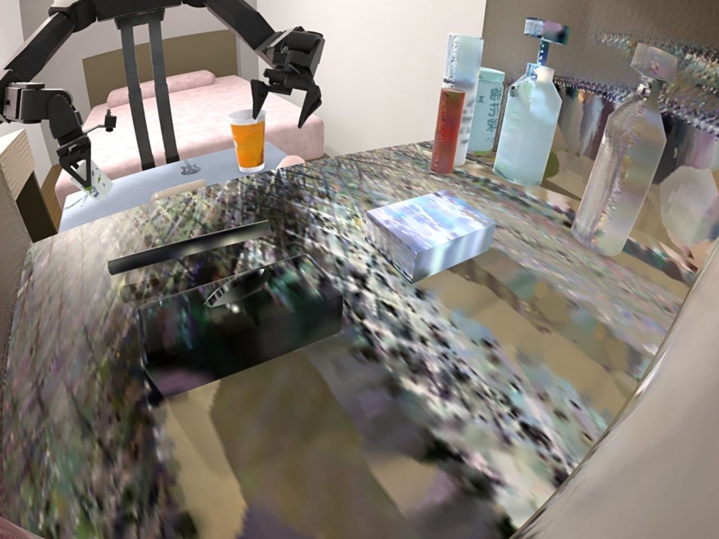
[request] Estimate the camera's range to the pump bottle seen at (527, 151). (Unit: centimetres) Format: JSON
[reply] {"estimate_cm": 28.2}
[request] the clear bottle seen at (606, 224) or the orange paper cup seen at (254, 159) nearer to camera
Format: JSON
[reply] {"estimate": "clear bottle"}
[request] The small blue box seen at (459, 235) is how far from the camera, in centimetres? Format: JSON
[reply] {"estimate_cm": 19.2}
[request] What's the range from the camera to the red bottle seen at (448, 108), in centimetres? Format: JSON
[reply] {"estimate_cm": 27.0}
